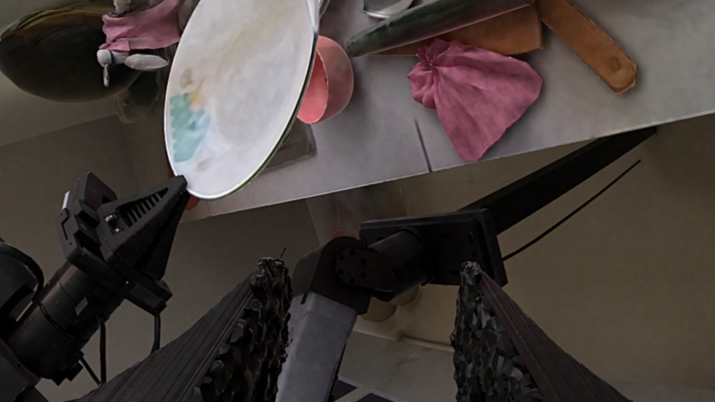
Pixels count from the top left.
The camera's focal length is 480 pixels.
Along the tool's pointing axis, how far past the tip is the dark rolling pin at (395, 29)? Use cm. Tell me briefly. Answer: Estimated 36.8cm.
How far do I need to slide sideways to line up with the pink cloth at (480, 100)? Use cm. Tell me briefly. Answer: 9.3cm to the right, approximately.
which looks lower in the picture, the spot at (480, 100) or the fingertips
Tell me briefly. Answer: In the picture, the fingertips appear lower than the spot at (480, 100).
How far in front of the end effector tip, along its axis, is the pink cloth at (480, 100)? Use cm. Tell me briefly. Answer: Estimated 31.6cm.
